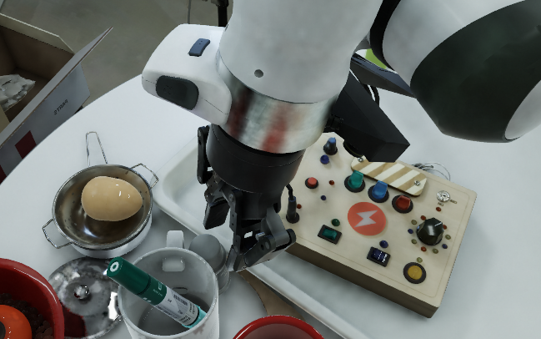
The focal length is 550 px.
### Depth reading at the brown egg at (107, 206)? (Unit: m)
0.555 metres

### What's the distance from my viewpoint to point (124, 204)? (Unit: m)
0.559 metres

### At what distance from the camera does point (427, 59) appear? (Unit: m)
0.313 metres

